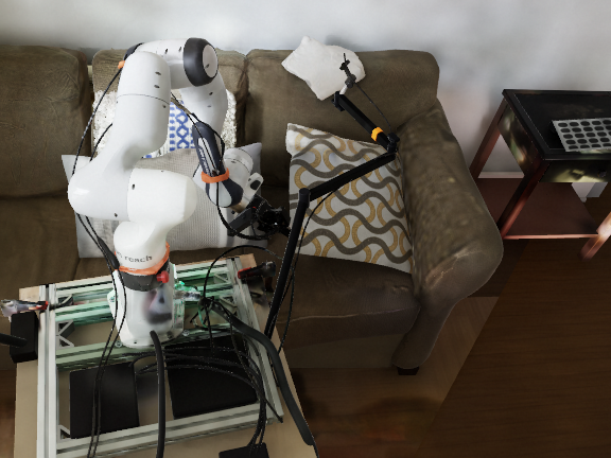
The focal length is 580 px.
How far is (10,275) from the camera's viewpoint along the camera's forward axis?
1749mm

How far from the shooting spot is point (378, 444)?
6.734 ft

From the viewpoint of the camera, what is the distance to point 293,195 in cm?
181.9

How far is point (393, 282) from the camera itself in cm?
191.9

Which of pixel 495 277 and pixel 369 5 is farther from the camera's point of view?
pixel 495 277

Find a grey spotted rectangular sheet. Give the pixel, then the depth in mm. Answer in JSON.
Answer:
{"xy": [605, 127], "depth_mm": 2319}

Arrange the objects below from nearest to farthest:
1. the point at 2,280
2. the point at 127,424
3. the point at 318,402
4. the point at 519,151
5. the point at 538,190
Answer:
the point at 127,424 → the point at 2,280 → the point at 318,402 → the point at 519,151 → the point at 538,190

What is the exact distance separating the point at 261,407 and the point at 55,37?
61.64 inches

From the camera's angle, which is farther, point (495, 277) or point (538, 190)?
point (538, 190)

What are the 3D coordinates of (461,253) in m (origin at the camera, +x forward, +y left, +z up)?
(1.749, -0.463, -0.074)

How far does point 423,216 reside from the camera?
6.319 feet

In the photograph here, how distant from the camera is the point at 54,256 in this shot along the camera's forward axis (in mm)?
1836

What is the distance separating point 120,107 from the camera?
115.0 cm

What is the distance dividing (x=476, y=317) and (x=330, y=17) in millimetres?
1356

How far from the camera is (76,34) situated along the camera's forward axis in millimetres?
2058

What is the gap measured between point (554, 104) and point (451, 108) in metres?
0.41

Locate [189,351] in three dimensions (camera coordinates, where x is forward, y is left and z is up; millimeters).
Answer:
(1321, 266, -280)

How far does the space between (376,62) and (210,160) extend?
35.79 inches
